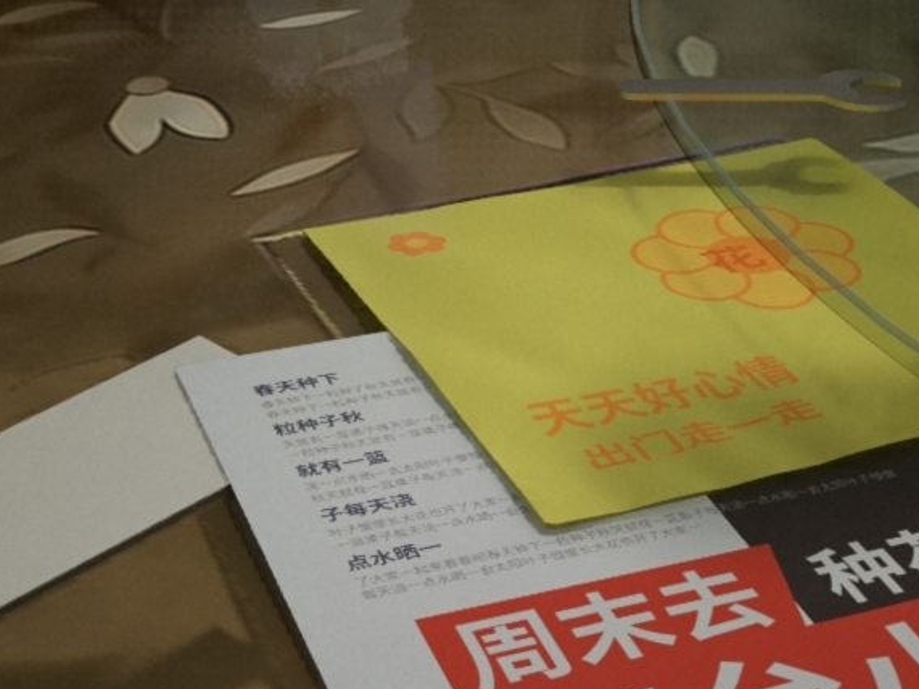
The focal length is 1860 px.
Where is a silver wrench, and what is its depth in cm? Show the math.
Position in the image: (840, 89)
Edge pixels: (616, 90), (856, 90)
Size in pixels = 856 − 616 = 240 px
True size ≈ 6.5 cm
Distance = focal length × true size ÷ size in pixels = 1860 × 6.5 ÷ 240 = 50.4 cm
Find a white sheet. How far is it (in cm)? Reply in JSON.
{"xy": [61, 482], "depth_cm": 38.6}
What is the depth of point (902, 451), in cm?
40.3
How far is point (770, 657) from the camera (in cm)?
34.4
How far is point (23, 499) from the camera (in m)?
0.38
